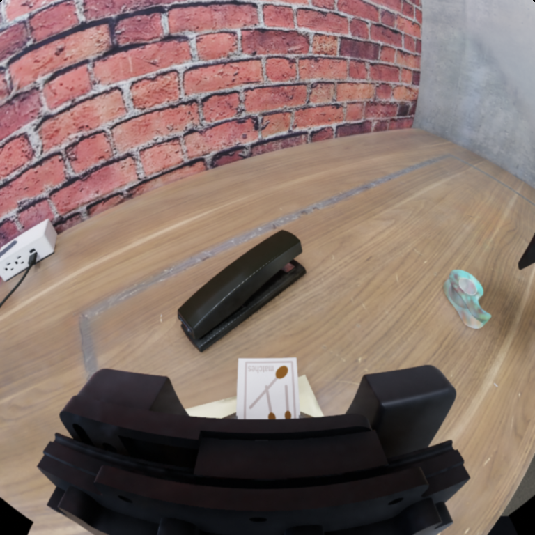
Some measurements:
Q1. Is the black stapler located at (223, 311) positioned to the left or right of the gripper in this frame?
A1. left

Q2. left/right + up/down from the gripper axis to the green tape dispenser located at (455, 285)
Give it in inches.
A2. right by 9.1; up by 1.3

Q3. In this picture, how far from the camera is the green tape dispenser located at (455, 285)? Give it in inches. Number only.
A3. 10.2

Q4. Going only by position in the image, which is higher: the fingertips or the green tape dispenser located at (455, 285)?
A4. the green tape dispenser located at (455, 285)

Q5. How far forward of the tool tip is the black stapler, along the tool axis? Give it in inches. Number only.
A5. 4.3

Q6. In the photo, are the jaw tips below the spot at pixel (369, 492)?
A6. no

